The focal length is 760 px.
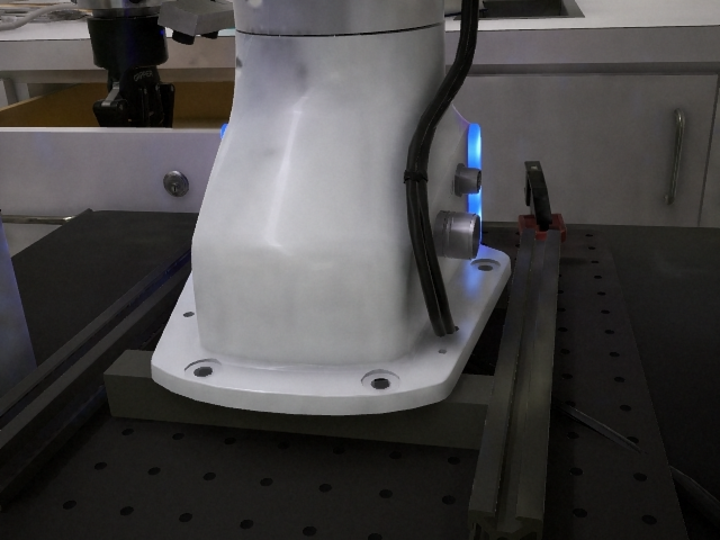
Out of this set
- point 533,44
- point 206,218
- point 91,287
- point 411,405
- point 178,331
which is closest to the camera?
point 411,405

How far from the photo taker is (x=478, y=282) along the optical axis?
16.12 inches

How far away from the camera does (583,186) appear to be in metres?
0.915

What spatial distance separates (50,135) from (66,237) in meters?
0.133

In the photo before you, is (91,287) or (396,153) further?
(91,287)

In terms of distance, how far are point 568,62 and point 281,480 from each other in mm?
688

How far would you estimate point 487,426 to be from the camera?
306mm

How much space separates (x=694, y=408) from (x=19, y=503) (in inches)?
12.28

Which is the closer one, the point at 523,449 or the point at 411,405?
the point at 523,449

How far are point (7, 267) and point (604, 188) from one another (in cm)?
71.5

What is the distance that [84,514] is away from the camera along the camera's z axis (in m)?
0.306

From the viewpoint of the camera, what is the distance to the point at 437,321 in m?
0.336

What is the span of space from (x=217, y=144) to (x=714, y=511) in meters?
0.512

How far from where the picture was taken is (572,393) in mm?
372

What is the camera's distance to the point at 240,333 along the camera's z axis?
0.337 metres

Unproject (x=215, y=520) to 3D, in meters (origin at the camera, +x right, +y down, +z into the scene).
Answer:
(-0.057, 0.099, 0.300)

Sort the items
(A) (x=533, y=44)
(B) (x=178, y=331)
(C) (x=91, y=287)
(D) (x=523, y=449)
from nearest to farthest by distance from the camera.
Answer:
(D) (x=523, y=449)
(B) (x=178, y=331)
(C) (x=91, y=287)
(A) (x=533, y=44)

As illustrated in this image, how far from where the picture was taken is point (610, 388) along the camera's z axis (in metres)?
0.375

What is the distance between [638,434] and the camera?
33.9cm

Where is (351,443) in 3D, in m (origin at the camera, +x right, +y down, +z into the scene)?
(-0.004, 0.078, 0.342)

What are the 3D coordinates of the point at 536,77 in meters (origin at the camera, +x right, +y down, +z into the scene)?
(0.202, -0.222, 0.876)

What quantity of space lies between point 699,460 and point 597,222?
2.046 feet
